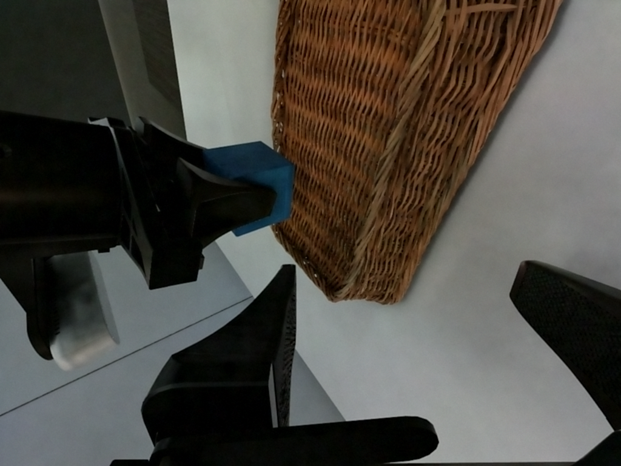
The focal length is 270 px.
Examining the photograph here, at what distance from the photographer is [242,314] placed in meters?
0.08

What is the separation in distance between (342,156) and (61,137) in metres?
0.16

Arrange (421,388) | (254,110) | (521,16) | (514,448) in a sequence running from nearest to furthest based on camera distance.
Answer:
(521,16), (514,448), (421,388), (254,110)

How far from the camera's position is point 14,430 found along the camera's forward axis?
1.384ft

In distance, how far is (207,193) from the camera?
0.454 ft

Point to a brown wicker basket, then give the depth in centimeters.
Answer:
[507,73], 14.7 centimeters

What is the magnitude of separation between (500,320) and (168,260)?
0.23 metres

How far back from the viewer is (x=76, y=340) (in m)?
0.14

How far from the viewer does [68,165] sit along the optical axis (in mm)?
116

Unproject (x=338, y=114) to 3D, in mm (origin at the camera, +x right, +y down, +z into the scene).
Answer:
(21, -88, 199)

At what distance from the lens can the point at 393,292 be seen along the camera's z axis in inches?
10.42

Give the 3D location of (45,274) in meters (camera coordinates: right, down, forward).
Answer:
(-0.165, 0.026, 0.166)

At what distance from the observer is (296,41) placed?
0.21m

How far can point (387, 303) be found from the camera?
279 millimetres

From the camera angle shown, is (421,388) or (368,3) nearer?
(368,3)

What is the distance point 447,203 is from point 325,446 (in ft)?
0.64

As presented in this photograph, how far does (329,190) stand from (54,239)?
180 mm

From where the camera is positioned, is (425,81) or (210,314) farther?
(210,314)
